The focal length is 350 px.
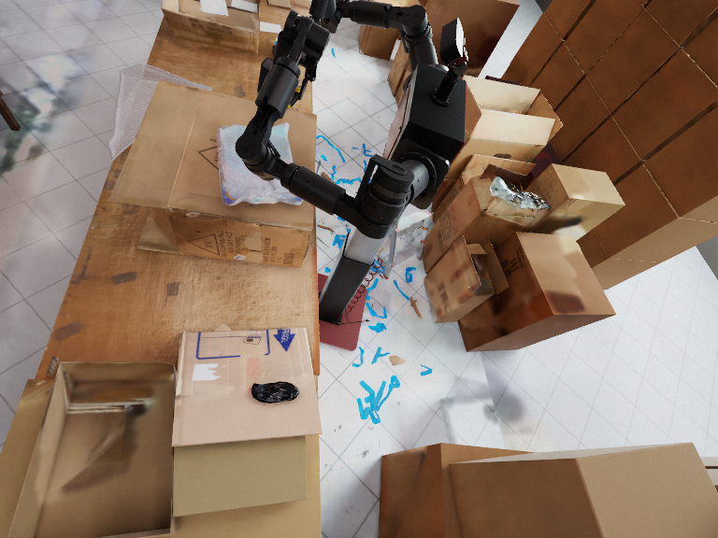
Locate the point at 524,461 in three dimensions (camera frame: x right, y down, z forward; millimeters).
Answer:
(486, 566, 1034)

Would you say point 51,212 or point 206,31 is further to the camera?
point 51,212

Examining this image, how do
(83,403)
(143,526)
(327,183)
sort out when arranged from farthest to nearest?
(83,403) → (143,526) → (327,183)

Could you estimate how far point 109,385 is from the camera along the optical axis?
3.450 feet

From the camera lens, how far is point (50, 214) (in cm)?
214.0

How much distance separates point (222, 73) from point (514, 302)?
80.49 inches

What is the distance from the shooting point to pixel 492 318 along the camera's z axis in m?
2.23

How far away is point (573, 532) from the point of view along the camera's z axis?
0.87 m

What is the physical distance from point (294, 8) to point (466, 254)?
200.8 centimetres

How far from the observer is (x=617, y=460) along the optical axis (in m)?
0.91

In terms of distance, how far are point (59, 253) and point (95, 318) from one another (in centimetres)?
130.2

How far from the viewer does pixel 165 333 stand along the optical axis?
46.00 inches

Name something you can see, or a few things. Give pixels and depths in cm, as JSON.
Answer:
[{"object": "carton", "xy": [551, 275], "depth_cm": 194.1}]

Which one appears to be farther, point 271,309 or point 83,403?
point 271,309

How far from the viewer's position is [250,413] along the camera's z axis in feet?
3.33

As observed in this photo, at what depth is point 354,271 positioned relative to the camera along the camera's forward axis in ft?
5.70

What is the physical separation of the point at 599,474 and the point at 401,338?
1.56m

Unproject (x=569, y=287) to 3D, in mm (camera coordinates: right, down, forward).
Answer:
(1156, 100, 1934)
